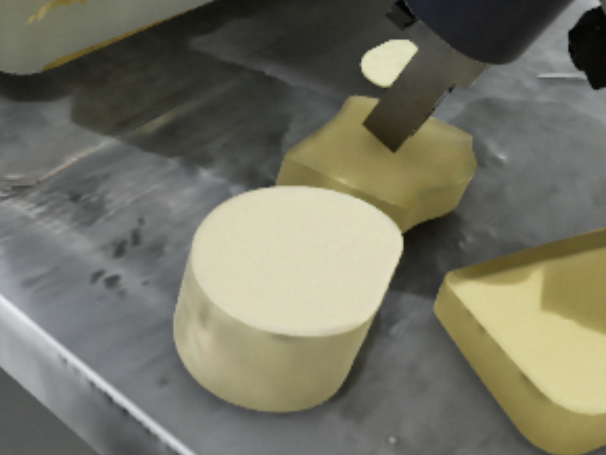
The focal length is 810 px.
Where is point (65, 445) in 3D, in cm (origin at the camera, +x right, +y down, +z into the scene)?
(-26.8, 24.5, 93.4)

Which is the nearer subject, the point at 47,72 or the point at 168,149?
the point at 168,149

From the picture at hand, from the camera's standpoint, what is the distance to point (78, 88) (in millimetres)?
383

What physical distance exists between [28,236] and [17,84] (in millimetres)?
108

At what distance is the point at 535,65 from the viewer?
18.20 inches

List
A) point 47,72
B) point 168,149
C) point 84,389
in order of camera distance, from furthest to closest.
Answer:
point 47,72
point 168,149
point 84,389

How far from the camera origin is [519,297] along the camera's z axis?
283 mm

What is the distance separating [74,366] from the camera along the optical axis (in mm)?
263

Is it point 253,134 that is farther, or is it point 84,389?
point 253,134

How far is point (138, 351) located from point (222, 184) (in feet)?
0.313

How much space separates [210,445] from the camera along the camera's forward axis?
0.804 feet

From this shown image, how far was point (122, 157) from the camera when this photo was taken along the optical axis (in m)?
0.347

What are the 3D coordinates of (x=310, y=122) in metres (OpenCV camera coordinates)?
(0.004, -0.051, 0.387)

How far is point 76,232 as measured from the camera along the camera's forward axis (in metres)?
0.308

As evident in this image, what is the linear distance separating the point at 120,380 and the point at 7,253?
73 millimetres

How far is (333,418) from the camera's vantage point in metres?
0.258

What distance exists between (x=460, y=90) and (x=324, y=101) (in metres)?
0.079

